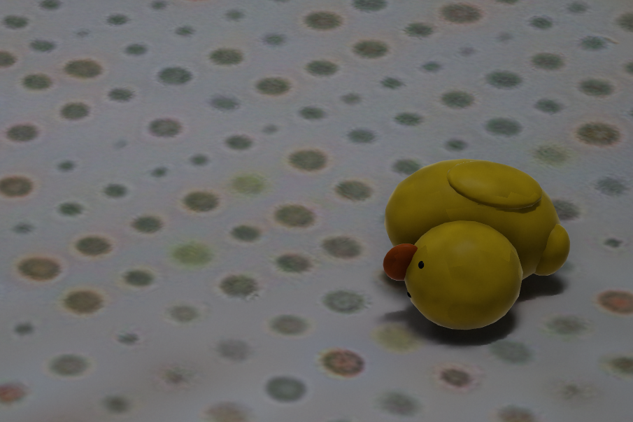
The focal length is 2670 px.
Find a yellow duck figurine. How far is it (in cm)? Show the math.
Location: (454, 249)
Endpoints: (406, 287), (534, 179)
Size in the image = sqrt((534 - 406)^2 + (287 - 179)^2) = 167 px
Physical size: about 3.5 cm
Depth = focal length * physical size / size in the image = 2670 * 3.5 / 167 = 56.0 cm
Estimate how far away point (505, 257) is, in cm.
54.4
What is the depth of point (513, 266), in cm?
54.5
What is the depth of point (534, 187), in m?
0.553
